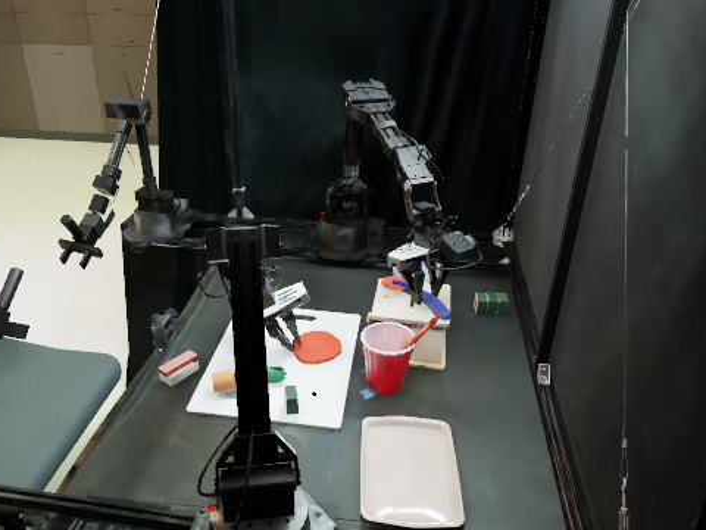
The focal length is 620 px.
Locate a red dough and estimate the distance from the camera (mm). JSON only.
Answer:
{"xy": [312, 343], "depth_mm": 1243}

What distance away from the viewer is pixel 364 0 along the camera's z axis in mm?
1498

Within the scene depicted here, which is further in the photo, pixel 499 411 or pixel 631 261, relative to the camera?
pixel 499 411

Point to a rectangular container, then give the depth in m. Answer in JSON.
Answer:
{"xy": [412, 461], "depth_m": 0.997}

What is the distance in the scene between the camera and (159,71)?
5.481ft

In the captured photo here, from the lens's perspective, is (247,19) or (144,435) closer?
(144,435)

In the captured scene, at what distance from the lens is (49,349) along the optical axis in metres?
1.50

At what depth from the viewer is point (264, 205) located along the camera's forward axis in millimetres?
1768

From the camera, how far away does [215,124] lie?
1696mm

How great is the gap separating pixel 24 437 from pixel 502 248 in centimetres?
124.1

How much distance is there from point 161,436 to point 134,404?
0.346ft

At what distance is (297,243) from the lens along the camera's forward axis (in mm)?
1684

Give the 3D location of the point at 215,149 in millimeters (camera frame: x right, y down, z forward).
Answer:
(-391, -328, 1730)

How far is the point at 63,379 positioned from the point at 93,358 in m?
0.09

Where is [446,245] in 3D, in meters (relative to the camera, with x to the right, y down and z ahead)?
(0.163, -0.035, 1.095)

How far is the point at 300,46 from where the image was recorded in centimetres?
155.1

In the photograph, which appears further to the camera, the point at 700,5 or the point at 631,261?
the point at 631,261

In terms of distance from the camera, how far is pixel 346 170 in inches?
59.22

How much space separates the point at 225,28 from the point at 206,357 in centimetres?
83.5
